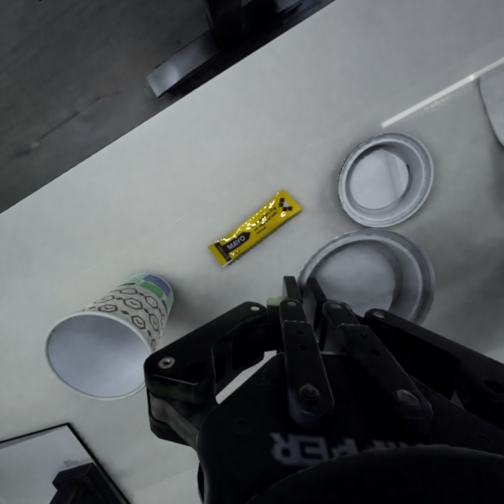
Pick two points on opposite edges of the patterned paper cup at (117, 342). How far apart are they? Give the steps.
Physical size ≈ 8.6 cm
Opposite edges: (94, 301), (144, 387)
Size in pixels = sqrt((144 - 94)^2 + (387 - 301)^2) = 99 px
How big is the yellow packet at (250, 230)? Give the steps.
Physical size ≈ 11.0 cm
Opposite edges: (215, 257), (292, 198)
Size in pixels = sqrt((292 - 215)^2 + (257 - 198)^2) = 97 px
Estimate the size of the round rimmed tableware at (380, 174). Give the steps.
Physical size ≈ 9.1 cm
Opposite edges: (355, 149), (416, 210)
Size in pixels = sqrt((416 - 355)^2 + (210 - 149)^2) = 86 px
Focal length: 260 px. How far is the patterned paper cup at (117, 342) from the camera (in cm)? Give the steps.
Depth = focal length * physical size / size in pixels = 260 * 8.6 / 99 = 22.6 cm
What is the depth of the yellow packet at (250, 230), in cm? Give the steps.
Depth = focal length * physical size / size in pixels = 260 * 11.0 / 97 = 29.5 cm
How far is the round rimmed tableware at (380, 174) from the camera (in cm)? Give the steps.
Depth = focal length * physical size / size in pixels = 260 * 9.1 / 86 = 27.5 cm
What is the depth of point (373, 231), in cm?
15.5
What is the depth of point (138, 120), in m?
1.02
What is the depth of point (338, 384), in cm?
8.0
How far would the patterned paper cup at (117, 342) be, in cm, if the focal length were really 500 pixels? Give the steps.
Depth = focal length * physical size / size in pixels = 500 * 8.6 / 99 = 43.4 cm
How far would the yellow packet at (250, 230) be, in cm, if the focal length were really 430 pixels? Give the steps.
Depth = focal length * physical size / size in pixels = 430 * 11.0 / 97 = 48.8 cm
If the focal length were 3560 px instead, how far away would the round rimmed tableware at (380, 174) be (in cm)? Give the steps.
Depth = focal length * physical size / size in pixels = 3560 * 9.1 / 86 = 376.7 cm
